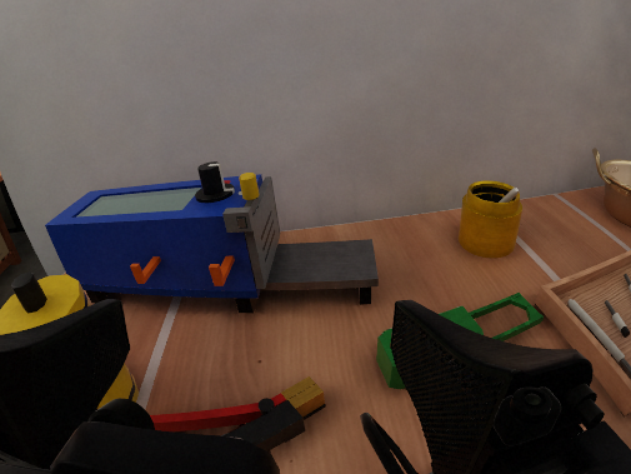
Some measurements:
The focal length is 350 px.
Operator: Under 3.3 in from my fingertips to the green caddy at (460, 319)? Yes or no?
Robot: no
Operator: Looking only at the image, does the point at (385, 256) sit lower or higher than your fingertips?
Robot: higher
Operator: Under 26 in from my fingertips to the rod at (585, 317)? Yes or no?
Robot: yes
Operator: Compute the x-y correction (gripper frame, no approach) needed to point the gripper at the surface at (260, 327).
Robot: 0.7 in left, 4.7 in down
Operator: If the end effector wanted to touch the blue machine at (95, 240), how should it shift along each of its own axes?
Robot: 7.6 in left, 1.4 in down, 8.1 in forward
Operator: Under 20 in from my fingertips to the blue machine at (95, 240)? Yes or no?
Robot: yes
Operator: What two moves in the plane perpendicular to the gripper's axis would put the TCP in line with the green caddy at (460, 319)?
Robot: 5.9 in right, 2.9 in down
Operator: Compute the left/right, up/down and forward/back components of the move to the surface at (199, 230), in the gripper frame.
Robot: 2.7 in left, 0.6 in down, 7.3 in forward
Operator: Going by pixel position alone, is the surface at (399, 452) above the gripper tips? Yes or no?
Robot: no
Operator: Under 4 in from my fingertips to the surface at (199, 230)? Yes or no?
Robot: no
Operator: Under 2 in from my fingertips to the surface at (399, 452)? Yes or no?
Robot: no
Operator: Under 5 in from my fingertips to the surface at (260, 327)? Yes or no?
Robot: no
